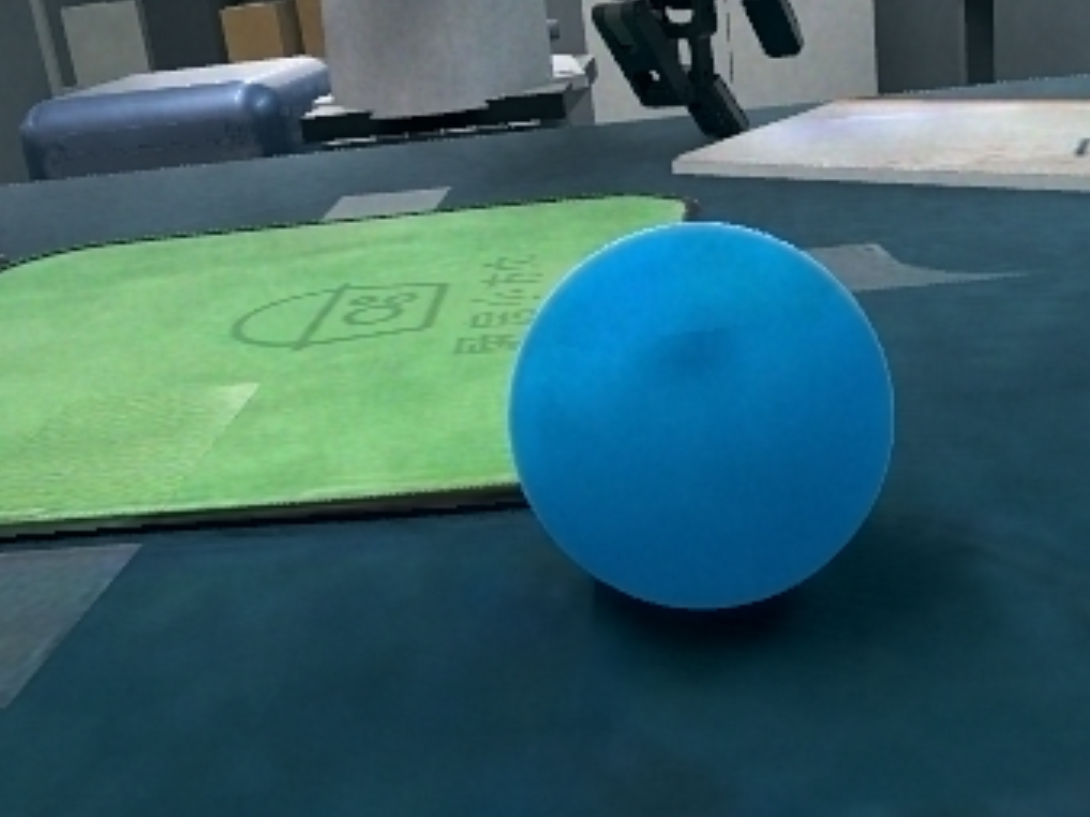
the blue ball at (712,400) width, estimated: 60 millimeters
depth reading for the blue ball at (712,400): 181 millimeters
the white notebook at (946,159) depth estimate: 507 millimeters
